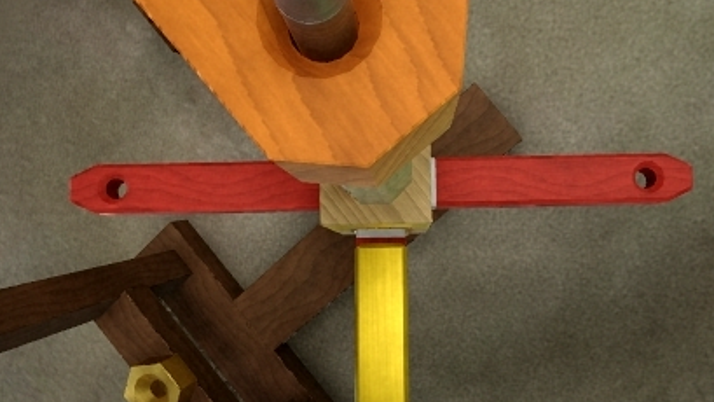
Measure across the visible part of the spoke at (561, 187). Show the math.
True size ≈ 1.8 cm
Edge pixels: (561, 155), (562, 205)
Size in the image = sqrt((562 - 561)^2 + (205 - 155)^2) = 50 px
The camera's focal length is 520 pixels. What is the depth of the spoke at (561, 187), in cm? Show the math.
Distance = focal length * true size / size in the image = 520 * 1.8 / 50 = 18.7 cm
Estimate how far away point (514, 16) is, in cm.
25.7
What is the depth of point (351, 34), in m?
0.060
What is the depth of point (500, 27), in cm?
25.9
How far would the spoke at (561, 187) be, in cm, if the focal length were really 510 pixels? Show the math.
Distance = focal length * true size / size in the image = 510 * 1.8 / 50 = 18.4 cm
